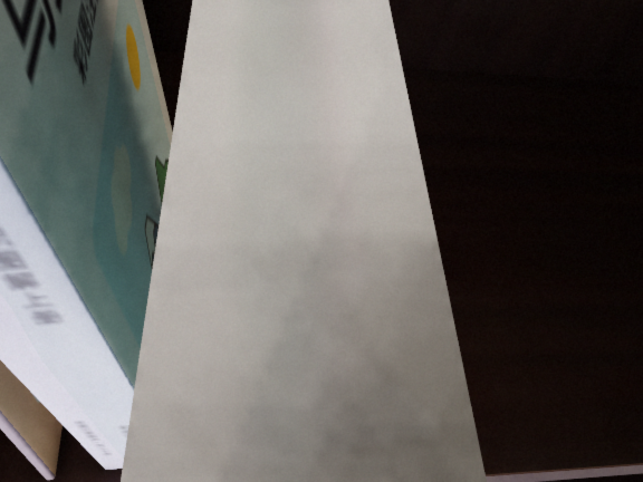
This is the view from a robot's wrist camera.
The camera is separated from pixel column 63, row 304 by thirteen centimetres.
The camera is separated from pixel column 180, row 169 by five centimetres.
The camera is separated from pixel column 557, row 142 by forty-one centimetres.
